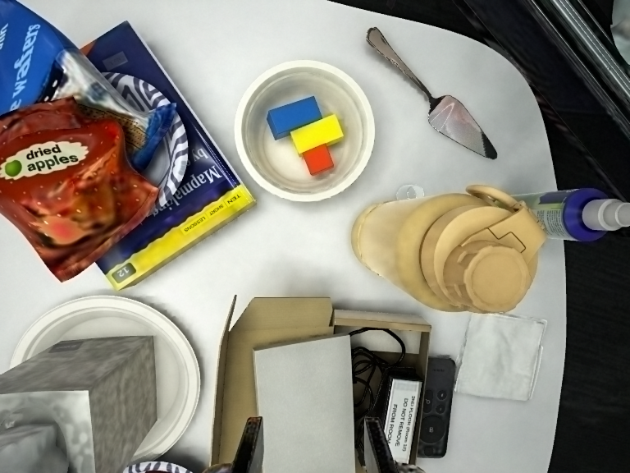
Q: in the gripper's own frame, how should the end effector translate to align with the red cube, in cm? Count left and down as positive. (-0.7, -17.4)
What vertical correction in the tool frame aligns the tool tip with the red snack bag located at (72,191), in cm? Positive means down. -12.2
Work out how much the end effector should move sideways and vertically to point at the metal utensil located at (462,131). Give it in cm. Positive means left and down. (-19.4, -20.9)
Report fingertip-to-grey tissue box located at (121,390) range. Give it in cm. 28.8
